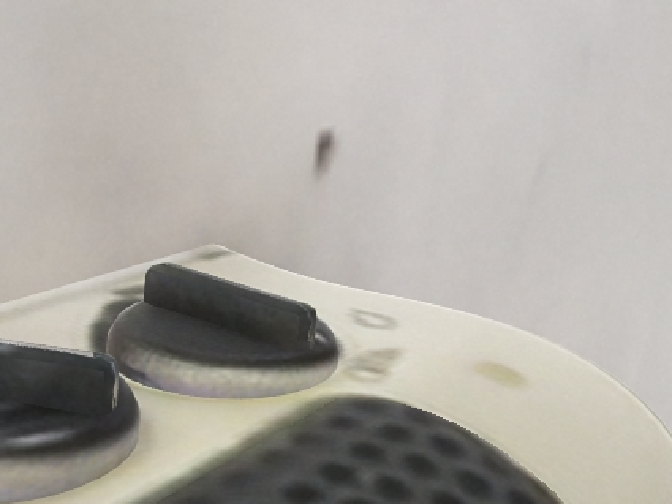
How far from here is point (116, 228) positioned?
0.580 ft

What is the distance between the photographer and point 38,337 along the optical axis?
0.495 ft

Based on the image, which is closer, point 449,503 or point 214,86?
point 449,503

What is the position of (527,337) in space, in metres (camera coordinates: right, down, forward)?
(0.033, 0.015, 0.176)

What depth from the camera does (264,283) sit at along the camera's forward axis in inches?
7.41

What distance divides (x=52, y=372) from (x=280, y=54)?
0.11 m

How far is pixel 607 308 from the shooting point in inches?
19.31

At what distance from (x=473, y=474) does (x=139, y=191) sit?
0.08 m

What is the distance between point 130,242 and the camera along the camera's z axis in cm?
18.1

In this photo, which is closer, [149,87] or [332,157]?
[149,87]

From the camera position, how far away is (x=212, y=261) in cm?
19.4

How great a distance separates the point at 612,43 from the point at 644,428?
0.897 feet

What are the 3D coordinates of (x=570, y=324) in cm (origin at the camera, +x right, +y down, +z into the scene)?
(10.0, 3.1, 43.9)

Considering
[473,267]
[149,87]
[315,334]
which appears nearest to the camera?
[315,334]

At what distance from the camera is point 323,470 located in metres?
0.12

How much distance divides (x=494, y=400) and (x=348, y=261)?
0.349 feet

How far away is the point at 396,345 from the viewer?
164 mm

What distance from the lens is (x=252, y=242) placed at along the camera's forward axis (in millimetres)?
214

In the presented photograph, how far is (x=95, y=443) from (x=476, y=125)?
21.2 cm

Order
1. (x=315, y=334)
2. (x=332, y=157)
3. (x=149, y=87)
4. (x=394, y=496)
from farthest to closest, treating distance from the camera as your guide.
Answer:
(x=332, y=157) → (x=149, y=87) → (x=315, y=334) → (x=394, y=496)

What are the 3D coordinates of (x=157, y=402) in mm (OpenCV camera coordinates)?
(-23, 20, 135)

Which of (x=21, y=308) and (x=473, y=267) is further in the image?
(x=473, y=267)

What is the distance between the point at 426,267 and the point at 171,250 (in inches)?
4.66
